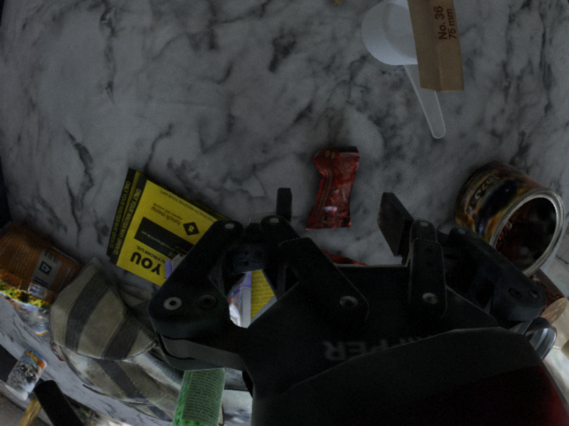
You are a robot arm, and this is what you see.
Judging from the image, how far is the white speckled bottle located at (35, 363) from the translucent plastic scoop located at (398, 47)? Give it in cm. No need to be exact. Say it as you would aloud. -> sixty-six centimetres
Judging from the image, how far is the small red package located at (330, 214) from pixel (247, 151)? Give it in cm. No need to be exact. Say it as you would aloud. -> eight centimetres
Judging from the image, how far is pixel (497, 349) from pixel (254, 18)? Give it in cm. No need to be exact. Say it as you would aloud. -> twenty-one centimetres
